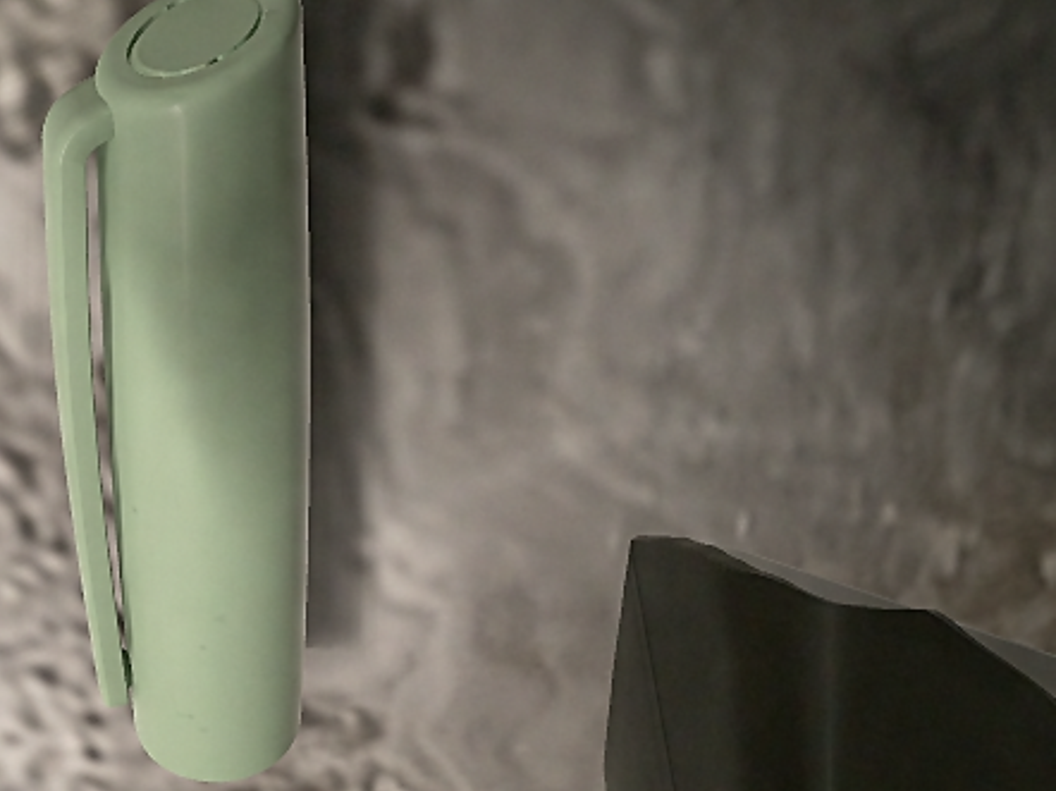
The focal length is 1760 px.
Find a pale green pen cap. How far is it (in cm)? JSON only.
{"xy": [235, 244], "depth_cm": 9.9}
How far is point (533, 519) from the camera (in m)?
0.131
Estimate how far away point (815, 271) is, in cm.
11.6
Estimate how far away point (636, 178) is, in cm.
11.2
